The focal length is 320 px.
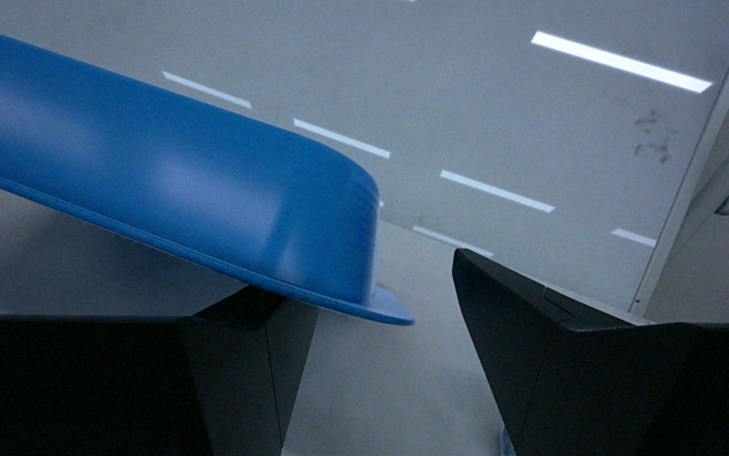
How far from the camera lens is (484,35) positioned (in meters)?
0.435

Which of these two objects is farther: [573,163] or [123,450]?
[573,163]

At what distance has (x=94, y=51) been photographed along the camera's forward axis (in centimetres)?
50.9

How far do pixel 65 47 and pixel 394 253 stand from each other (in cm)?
61.9

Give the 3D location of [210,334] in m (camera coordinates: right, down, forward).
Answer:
(-0.021, 0.014, 0.043)

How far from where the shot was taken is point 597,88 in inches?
16.54

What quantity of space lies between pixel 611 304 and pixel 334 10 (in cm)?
55.4

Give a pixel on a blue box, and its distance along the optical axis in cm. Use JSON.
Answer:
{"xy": [227, 198], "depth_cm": 7.0}

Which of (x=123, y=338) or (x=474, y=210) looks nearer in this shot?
(x=123, y=338)

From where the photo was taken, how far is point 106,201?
0.068 metres

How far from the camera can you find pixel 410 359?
258mm

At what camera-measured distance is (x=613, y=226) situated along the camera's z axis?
1.388 ft

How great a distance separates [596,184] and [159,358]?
51.3 centimetres

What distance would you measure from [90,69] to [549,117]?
48.1 cm

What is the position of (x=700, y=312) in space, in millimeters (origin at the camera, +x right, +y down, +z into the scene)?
(804, 202, 770)

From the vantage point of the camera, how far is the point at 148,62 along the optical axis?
0.498m

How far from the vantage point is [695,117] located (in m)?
0.407

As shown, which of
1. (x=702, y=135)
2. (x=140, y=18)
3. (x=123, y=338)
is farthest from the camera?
(x=140, y=18)
